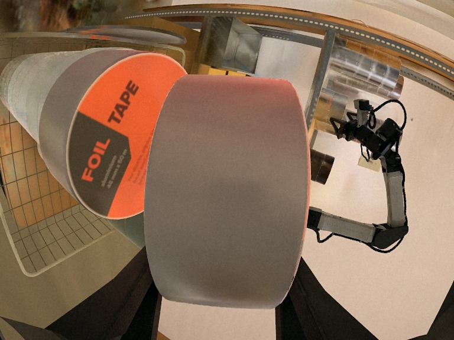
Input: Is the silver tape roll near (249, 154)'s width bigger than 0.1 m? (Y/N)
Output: N
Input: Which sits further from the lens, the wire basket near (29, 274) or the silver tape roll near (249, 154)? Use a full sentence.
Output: Given the silver tape roll near (249, 154) and the wire basket near (29, 274), the farther one from the lens is the wire basket.
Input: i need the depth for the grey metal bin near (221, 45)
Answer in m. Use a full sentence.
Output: From where the picture was taken, the grey metal bin near (221, 45) is about 0.789 m away.
